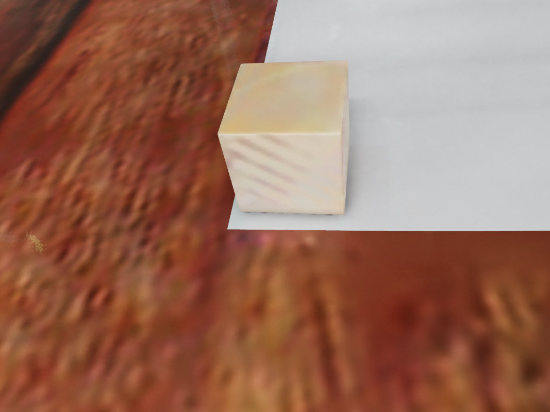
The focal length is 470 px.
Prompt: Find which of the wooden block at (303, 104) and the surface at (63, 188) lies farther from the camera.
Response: The surface at (63, 188)

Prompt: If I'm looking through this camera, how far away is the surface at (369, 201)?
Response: 0.133 meters

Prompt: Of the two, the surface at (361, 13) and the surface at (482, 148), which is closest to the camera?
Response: The surface at (482, 148)

